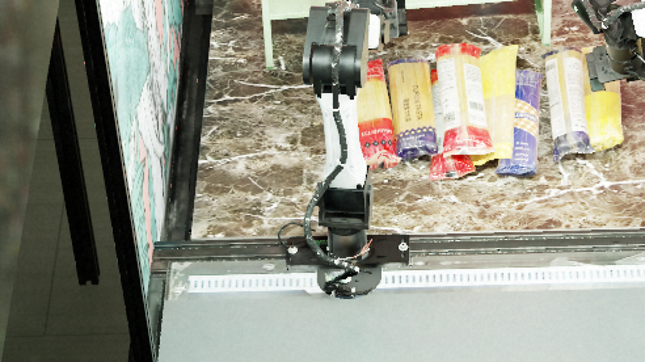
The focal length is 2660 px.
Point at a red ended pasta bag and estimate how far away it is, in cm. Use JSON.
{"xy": [456, 66], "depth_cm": 457.1}
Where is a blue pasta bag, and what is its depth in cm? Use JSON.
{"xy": [531, 88], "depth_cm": 458.1}
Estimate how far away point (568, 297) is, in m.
4.24
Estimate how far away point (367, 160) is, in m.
4.45
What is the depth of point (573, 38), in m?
4.73
